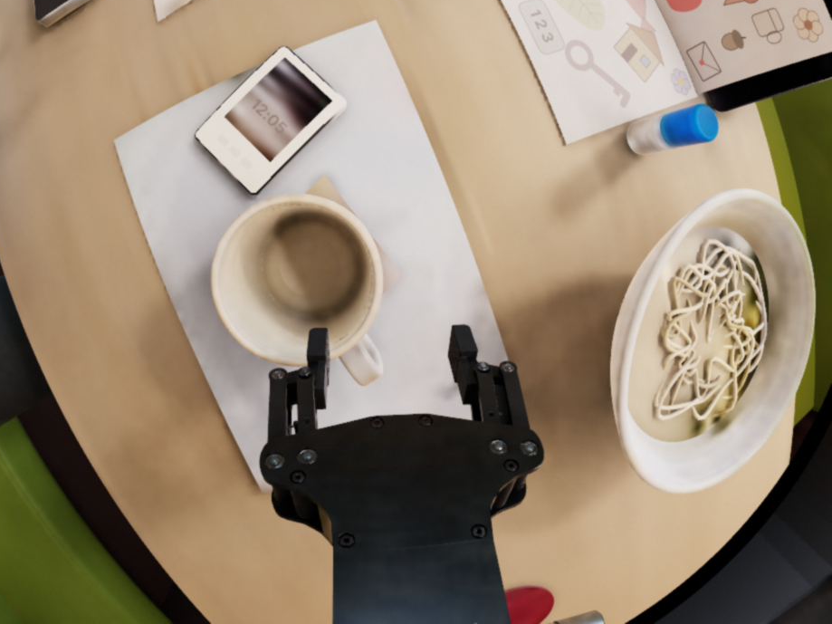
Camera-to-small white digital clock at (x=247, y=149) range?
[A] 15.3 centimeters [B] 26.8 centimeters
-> B
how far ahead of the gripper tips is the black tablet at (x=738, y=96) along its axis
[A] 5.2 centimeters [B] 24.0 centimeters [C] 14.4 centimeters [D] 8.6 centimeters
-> C
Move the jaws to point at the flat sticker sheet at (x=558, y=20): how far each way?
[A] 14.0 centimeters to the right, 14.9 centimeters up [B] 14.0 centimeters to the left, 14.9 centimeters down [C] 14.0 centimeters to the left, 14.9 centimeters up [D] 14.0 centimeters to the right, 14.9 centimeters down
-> A
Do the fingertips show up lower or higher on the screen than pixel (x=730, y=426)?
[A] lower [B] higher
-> B
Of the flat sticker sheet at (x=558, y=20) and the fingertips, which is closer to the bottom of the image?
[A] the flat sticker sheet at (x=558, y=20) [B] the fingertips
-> B
